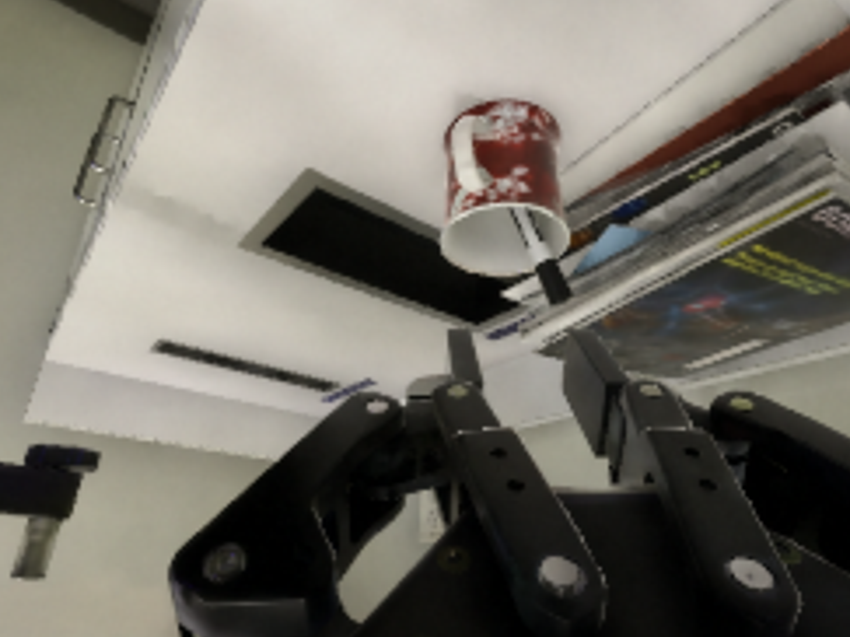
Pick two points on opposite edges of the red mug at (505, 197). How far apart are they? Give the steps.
True span ≈ 13.1 cm
Edges: (505, 98), (505, 276)
Span in pixels = 276 - 98 = 178 px
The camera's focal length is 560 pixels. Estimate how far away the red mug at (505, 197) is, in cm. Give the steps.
Depth = focal length × true span / span in pixels = 560 × 13.1 / 178 = 41.2 cm
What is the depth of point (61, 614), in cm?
88.0
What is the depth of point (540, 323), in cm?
51.7
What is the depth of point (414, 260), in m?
0.725
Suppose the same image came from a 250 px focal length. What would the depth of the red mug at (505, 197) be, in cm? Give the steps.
Depth = focal length × true span / span in pixels = 250 × 13.1 / 178 = 18.4 cm
